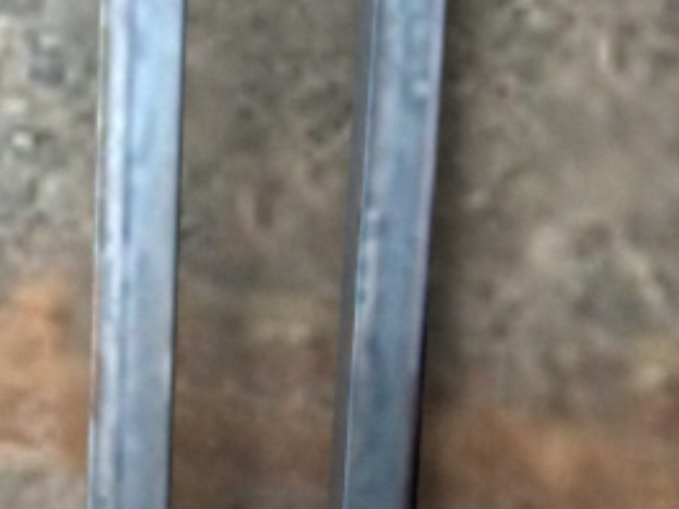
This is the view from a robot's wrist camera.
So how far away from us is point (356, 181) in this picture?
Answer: 13.0 cm
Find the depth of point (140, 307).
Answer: 10.6 cm
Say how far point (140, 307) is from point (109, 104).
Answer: 2.6 cm
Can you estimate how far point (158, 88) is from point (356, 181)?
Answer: 3.6 cm
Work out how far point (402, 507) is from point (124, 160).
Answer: 6.3 cm
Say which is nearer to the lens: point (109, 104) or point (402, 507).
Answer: point (109, 104)
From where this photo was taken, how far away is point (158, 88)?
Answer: 10.5 cm
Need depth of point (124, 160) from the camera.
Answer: 10.4 cm
